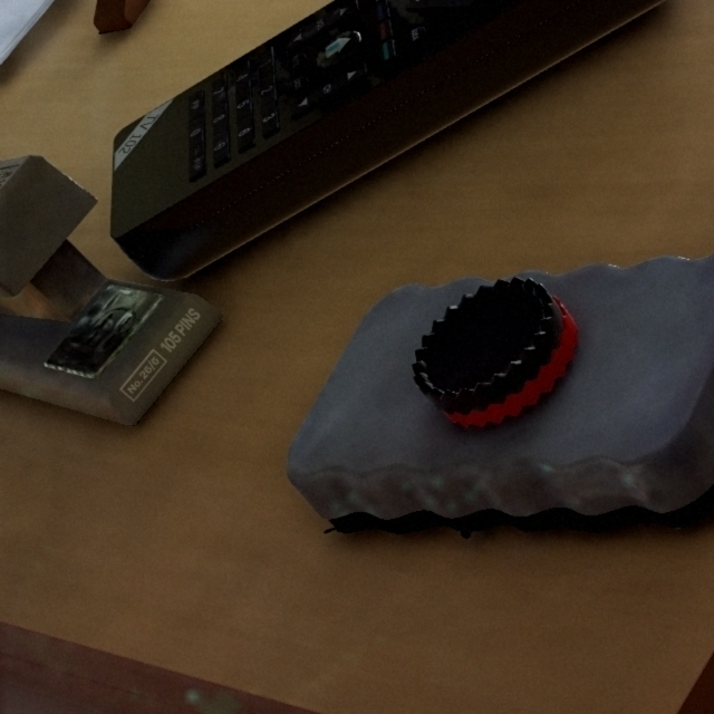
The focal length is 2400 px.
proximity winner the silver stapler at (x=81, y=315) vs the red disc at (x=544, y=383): The red disc
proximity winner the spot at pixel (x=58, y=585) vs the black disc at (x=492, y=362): The black disc at (x=492, y=362)
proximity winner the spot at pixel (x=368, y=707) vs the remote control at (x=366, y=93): The spot at pixel (x=368, y=707)
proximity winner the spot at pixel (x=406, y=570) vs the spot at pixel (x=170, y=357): The spot at pixel (x=406, y=570)
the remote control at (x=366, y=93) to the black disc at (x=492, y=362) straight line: 13.4 cm
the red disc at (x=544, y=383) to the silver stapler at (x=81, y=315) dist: 18.7 cm
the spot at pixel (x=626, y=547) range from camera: 46.2 cm
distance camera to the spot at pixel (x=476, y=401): 47.2 cm
